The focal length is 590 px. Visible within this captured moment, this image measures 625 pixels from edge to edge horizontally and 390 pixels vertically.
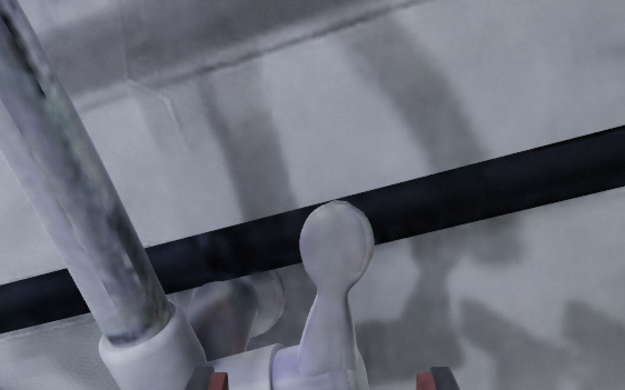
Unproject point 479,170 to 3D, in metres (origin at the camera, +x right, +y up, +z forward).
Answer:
(0.066, 0.010, 0.232)

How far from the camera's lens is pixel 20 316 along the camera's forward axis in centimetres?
28.4

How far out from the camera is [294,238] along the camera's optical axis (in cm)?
25.2

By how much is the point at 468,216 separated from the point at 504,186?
1.9cm

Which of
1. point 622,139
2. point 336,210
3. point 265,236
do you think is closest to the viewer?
point 336,210

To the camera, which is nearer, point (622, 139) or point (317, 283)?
point (317, 283)

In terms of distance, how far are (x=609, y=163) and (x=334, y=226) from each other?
0.393ft

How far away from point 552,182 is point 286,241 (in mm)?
111

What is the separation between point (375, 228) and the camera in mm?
247

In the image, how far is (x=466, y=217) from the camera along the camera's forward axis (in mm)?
241

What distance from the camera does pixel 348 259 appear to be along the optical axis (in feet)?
0.596

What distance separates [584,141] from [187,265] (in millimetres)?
172

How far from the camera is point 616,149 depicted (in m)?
0.223

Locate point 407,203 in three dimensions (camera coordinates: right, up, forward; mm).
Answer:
(39, -4, 241)

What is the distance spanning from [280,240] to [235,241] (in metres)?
0.020

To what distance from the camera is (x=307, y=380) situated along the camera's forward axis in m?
0.193

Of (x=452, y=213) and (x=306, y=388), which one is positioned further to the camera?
(x=452, y=213)

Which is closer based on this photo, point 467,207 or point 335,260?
point 335,260

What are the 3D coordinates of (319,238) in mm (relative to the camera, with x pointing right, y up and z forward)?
(2, -13, 180)

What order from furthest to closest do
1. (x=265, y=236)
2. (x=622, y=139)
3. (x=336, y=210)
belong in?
(x=265, y=236)
(x=622, y=139)
(x=336, y=210)

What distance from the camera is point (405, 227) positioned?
0.245 metres

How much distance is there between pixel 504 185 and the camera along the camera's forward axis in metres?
0.233

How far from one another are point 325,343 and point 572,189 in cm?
11.8
